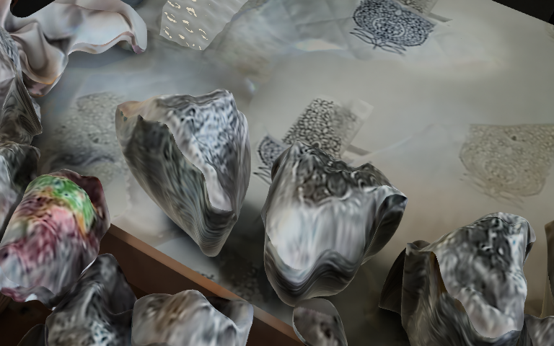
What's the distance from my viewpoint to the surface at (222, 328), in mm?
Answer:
443 millimetres
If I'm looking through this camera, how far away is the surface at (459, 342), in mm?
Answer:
463 millimetres
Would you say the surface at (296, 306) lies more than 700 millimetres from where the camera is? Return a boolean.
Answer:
False
